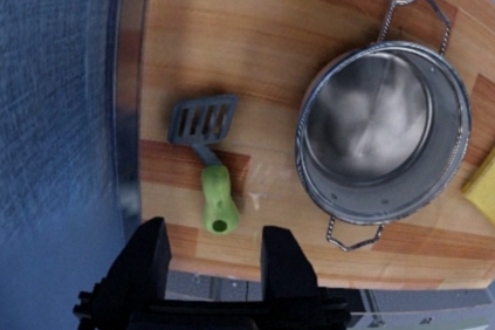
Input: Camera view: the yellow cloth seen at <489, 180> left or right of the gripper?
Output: right
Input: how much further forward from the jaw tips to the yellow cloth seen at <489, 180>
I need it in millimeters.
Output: Roughly 36 mm.
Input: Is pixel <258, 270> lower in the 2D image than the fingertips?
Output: Yes.
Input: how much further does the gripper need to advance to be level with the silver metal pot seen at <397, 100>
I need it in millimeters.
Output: 47 mm.
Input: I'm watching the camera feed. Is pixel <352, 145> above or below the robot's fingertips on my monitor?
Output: Pixel <352, 145> appears above the robot's fingertips in the picture.
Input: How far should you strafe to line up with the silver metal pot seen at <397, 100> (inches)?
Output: 3.9 in to the right, approximately.
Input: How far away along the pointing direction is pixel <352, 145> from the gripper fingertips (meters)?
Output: About 0.047 m, forward only.
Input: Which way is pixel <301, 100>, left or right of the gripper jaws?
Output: Right, no doubt.
